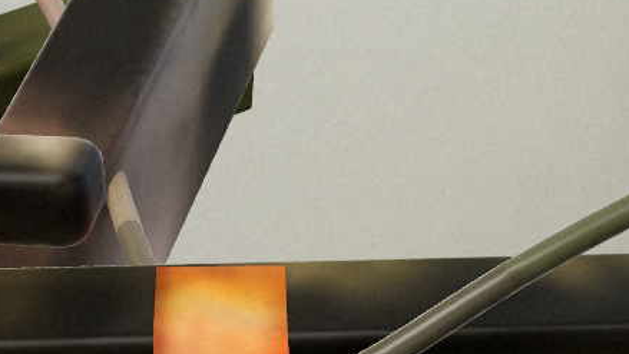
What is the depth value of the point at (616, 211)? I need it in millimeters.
365 millimeters from the camera.
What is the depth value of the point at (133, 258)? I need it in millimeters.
431 millimeters from the camera.
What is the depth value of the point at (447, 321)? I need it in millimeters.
370 millimeters from the camera.
